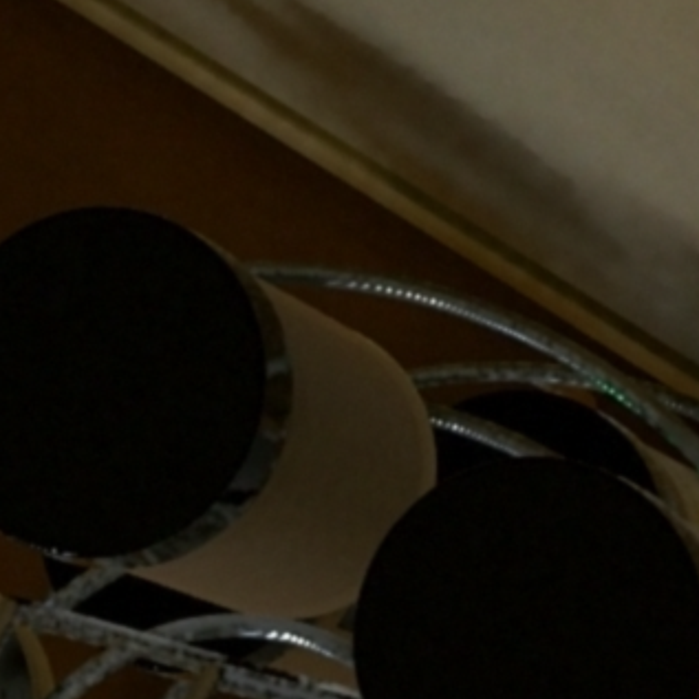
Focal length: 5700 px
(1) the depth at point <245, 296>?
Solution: 714 mm
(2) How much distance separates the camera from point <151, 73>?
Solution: 972 mm
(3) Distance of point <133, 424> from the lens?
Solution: 715 mm
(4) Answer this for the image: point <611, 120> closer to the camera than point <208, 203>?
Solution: yes
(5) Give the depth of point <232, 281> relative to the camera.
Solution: 715 mm
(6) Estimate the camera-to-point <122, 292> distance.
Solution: 718 mm
